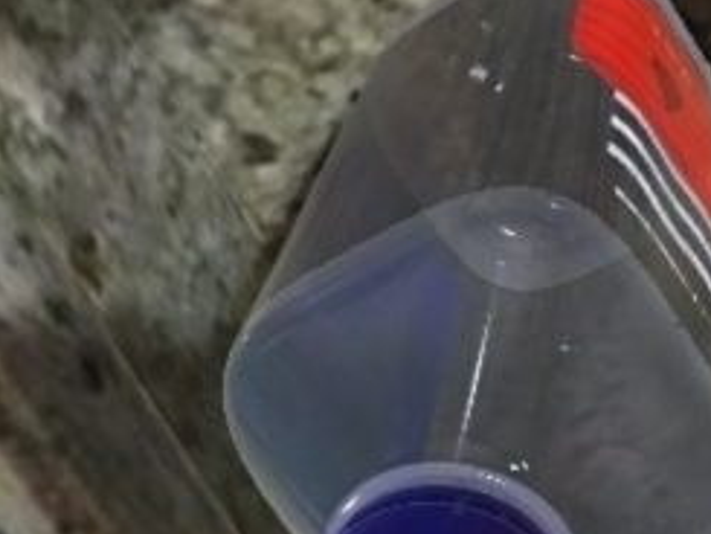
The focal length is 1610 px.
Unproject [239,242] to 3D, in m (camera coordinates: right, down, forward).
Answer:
(-0.025, -0.005, 0.346)

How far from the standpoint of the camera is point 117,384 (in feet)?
0.86

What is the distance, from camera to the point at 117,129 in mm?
315

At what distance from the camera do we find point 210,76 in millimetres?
339

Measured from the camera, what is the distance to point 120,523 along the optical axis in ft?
0.84

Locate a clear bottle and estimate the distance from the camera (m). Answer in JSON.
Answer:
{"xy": [468, 190], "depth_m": 0.207}

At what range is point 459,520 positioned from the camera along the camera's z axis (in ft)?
0.58

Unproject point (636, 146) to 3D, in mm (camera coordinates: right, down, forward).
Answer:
(41, -17, 232)

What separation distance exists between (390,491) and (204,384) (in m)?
0.13

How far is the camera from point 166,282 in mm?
311

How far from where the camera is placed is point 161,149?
1.078 ft

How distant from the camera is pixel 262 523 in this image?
1.016ft
